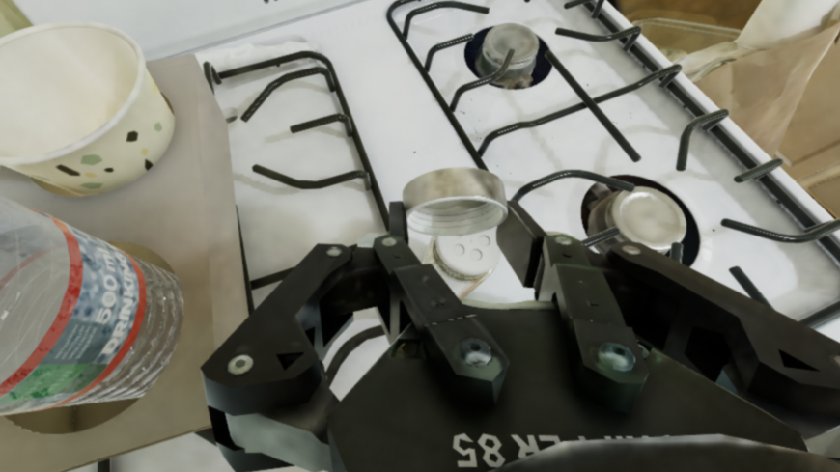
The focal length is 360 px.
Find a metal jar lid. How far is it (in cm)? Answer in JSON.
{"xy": [460, 211], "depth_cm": 17.9}
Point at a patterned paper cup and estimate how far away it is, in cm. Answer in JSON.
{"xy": [13, 93], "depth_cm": 19.5}
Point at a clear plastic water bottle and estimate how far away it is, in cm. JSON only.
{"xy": [36, 314], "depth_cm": 9.8}
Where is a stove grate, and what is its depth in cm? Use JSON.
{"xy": [807, 222], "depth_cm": 30.4}
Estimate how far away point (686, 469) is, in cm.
3.3
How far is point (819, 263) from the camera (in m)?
0.304
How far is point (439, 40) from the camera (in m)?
0.445
